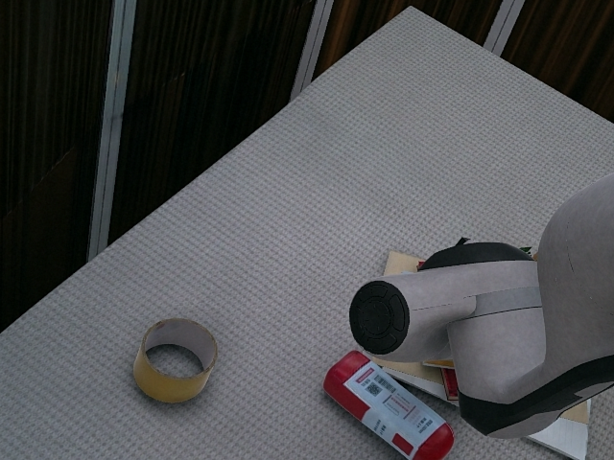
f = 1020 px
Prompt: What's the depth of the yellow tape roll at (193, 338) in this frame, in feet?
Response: around 3.8 feet

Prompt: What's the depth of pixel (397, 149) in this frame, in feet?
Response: around 5.0 feet

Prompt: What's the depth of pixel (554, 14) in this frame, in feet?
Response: around 7.0 feet

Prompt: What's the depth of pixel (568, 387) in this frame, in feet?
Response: around 2.6 feet

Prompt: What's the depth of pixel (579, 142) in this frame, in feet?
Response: around 5.4 feet

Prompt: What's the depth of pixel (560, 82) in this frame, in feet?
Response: around 7.4 feet

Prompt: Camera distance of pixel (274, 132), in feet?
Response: around 4.9 feet

